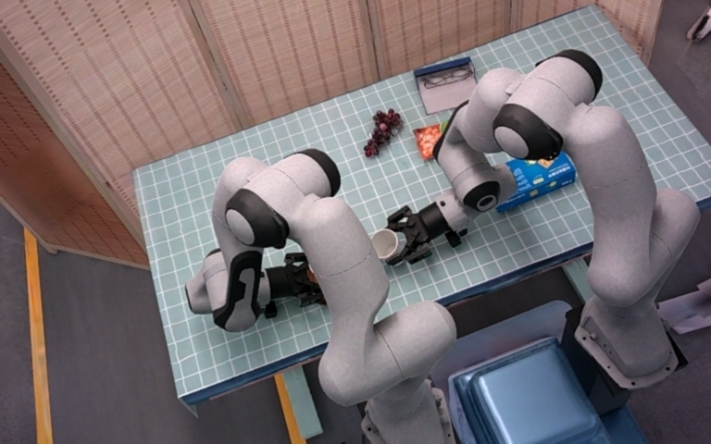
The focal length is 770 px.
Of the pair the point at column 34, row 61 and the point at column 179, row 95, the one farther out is the point at column 179, row 95.
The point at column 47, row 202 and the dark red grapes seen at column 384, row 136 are 1.2 metres apart.
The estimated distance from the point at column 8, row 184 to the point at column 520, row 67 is 1.6 metres.
